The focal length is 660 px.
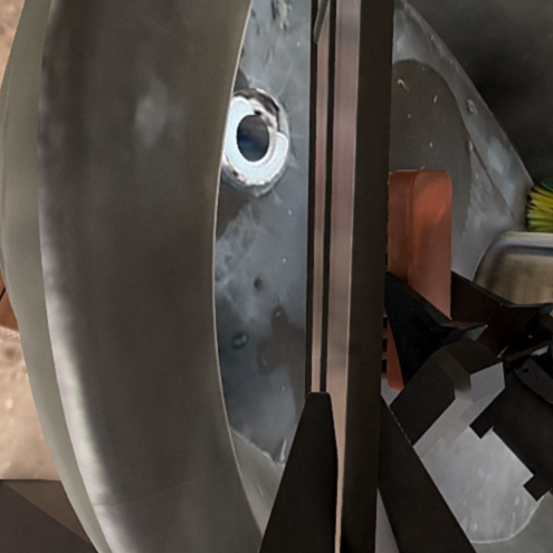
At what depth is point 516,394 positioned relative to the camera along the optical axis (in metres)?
0.365

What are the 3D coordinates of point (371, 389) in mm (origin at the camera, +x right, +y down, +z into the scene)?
(13, 16, 94)

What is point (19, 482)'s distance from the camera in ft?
3.736

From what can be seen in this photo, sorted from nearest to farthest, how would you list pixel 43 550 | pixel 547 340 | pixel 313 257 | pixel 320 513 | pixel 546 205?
pixel 320 513 → pixel 313 257 → pixel 547 340 → pixel 546 205 → pixel 43 550

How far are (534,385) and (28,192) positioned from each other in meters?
0.287

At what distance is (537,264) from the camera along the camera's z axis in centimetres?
53.4

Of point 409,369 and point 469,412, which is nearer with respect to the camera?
point 469,412

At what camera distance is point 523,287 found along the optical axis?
0.530m

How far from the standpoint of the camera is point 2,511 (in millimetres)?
1087

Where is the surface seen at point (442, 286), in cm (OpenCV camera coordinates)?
(10.9, 0.6, 43.8)

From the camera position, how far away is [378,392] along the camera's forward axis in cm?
9.4

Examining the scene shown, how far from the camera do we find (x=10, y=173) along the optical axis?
17.8 centimetres

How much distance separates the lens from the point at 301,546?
0.095 metres

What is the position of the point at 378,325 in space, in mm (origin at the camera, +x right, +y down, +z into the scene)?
(14, 7, 94)

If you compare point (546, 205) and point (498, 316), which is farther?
point (546, 205)

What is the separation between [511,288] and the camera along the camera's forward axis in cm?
53.6

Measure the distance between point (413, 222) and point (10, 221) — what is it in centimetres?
27.3

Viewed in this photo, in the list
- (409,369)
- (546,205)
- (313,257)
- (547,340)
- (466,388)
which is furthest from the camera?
(546,205)

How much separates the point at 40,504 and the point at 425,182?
88.6cm

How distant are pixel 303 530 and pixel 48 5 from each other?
0.132 metres

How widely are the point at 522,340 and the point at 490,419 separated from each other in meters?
0.073

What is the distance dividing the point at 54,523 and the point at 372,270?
1026 mm

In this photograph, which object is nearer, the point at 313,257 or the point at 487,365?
the point at 313,257
